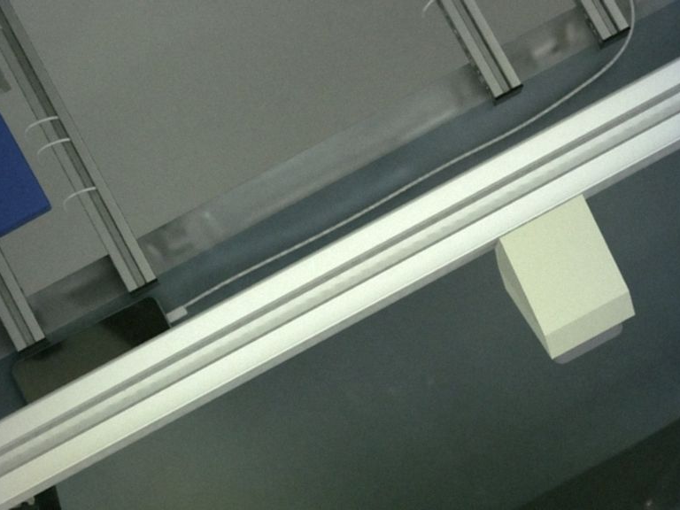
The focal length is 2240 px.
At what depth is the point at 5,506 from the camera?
118.8cm

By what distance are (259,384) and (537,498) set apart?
0.947 ft

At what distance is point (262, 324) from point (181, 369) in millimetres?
49

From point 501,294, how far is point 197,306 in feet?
0.969

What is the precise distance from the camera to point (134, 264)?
2163 millimetres

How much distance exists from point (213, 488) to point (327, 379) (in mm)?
151

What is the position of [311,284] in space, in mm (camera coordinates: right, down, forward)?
(-15, 16, 1181)

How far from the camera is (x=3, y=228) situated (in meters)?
2.174

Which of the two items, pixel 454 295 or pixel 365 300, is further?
pixel 454 295

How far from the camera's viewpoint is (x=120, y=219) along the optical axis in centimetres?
216.0

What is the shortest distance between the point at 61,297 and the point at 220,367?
1.029 metres

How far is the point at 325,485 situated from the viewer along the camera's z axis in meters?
2.152

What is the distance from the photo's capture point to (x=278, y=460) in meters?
2.156

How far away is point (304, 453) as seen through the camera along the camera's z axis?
2157 mm

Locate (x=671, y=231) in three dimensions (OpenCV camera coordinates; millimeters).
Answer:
(324, -23, 2190)

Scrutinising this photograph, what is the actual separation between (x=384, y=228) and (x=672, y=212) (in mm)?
1054

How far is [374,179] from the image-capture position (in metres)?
2.198

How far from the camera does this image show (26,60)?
2.192m

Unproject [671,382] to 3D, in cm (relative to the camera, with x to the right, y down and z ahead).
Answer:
(32.0, 12.3, 216.7)

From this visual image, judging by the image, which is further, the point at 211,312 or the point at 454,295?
the point at 454,295
